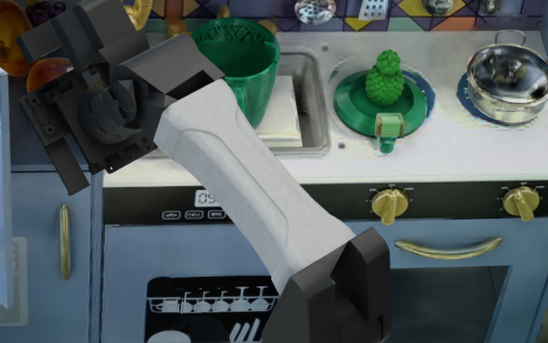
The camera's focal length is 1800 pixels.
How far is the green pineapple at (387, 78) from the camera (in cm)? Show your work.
Actual span: about 4.1 cm
Edges: (369, 69), (403, 86)
Apparent span = sqrt((403 - 369)^2 + (86 - 69)^2) = 38 px
Depth = focal length * actual span / apparent span = 1800 * 4.1 / 38 = 194.2 cm
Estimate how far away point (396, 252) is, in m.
2.013
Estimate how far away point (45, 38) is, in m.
1.615
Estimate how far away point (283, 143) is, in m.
1.950
